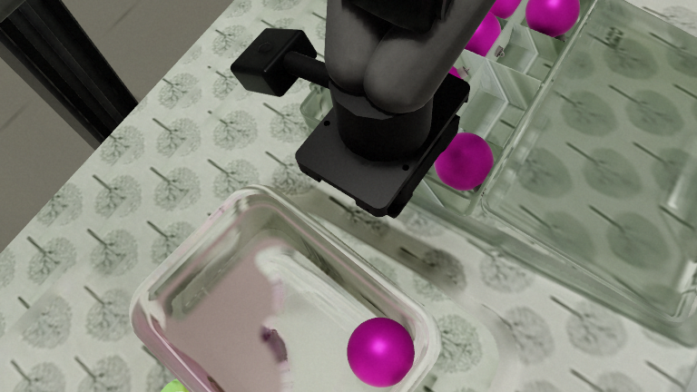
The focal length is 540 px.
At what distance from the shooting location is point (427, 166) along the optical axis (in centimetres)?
33.9

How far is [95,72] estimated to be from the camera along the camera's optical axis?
0.876 meters

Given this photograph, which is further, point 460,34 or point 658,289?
point 658,289

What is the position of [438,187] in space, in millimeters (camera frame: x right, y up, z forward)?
(83, 8, 494)

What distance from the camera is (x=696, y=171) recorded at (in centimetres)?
51.6

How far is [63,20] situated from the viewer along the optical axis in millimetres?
765

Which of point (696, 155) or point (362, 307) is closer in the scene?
point (362, 307)

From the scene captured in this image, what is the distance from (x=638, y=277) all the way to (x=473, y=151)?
182 millimetres

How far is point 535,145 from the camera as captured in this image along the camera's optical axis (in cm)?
51.6

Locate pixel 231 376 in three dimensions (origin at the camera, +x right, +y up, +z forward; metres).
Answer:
(-0.102, -0.158, 0.474)

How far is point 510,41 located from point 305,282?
35.1 cm

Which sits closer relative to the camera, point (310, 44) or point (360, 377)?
point (310, 44)

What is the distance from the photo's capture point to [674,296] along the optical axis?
47.3 cm

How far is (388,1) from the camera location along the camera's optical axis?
236 millimetres

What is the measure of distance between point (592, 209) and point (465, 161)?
0.417 feet

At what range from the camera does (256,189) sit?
1.549 ft

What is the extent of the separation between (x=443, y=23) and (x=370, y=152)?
0.300 ft
